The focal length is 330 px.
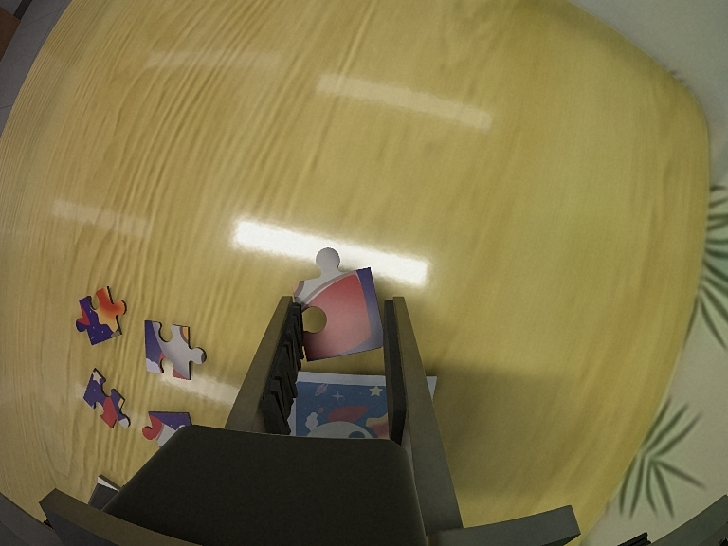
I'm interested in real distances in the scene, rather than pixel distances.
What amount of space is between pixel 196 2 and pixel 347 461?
0.268 meters

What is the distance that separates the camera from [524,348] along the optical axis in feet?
0.536

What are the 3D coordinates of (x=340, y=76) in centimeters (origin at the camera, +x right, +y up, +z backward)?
(-1.3, 10.7, -15.9)

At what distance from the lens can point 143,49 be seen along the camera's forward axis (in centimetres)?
15.7

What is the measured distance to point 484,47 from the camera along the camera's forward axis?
0.522 ft

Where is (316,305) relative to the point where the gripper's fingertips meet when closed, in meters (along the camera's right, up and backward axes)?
(-0.010, 0.005, -0.002)

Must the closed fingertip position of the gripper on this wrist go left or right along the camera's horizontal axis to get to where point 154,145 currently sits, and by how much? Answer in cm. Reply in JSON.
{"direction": "left", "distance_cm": 11.6}

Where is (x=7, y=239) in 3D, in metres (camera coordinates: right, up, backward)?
(-0.292, 0.028, -0.159)

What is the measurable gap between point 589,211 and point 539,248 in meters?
0.043

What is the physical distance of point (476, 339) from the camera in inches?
6.42

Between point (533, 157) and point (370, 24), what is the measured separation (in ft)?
0.400

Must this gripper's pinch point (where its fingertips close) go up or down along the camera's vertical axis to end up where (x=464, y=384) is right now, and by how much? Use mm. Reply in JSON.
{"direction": "down", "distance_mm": 41}

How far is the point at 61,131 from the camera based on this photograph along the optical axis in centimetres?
15.8

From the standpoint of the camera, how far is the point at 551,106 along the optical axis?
0.160 m

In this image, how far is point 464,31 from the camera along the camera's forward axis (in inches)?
6.25

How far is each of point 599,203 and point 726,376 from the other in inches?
5.99

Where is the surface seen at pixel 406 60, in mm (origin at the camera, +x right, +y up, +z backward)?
(24, 119, -159)

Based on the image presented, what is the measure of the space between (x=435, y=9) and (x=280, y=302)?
0.634ft

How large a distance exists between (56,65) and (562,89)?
1.276ft

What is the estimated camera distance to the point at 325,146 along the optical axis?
0.526 feet

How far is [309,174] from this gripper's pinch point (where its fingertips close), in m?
0.080

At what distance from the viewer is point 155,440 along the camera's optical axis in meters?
0.164
